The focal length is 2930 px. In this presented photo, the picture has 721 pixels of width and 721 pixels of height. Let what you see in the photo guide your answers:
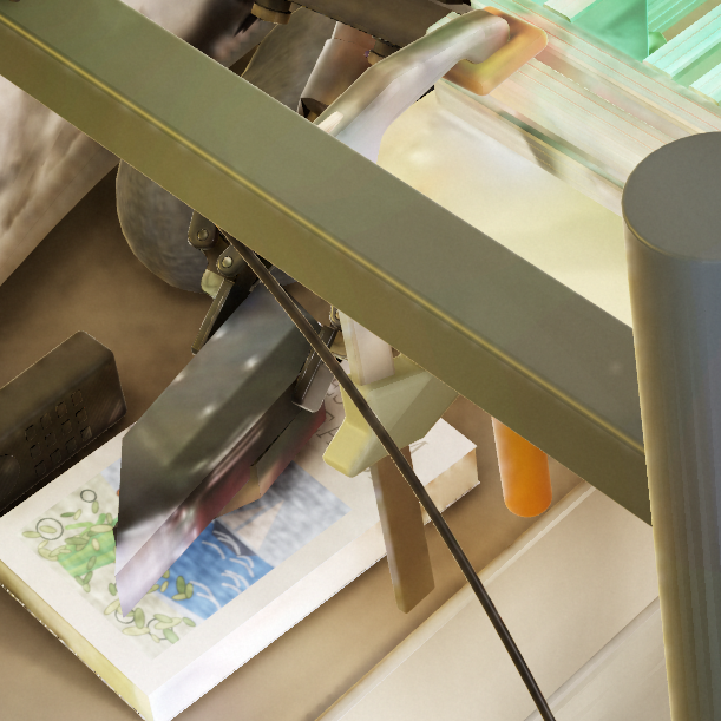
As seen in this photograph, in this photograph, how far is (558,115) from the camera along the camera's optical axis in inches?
41.32

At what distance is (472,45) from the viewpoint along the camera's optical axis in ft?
3.44

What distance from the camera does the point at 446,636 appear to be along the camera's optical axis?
1.34 metres

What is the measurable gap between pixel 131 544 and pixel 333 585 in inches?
4.60

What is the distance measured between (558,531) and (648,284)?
855mm

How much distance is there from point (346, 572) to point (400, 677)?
0.05 meters

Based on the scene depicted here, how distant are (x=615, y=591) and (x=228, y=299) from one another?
251mm

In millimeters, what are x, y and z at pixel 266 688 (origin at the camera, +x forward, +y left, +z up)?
(1310, 42, -146)

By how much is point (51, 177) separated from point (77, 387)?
0.376 ft

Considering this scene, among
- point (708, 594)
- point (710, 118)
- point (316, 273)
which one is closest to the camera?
point (708, 594)

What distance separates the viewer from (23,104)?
55.58 inches

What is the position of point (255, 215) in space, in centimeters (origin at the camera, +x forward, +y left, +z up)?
(65.6, 2.3, 3.2)

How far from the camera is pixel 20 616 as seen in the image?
1.34 metres

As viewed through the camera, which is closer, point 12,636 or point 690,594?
point 690,594

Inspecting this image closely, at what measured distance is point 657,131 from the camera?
1031 millimetres

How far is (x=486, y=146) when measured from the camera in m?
1.10

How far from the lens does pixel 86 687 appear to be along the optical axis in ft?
4.31

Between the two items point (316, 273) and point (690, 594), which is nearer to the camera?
point (690, 594)

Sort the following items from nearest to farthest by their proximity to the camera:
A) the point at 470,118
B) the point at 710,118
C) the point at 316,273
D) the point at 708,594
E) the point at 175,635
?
the point at 708,594, the point at 316,273, the point at 710,118, the point at 470,118, the point at 175,635

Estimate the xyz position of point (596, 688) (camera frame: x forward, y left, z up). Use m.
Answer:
(1.491, -0.120, -0.167)

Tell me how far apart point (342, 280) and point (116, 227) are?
2.910ft

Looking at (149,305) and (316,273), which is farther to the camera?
(149,305)

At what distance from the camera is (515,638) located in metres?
1.39
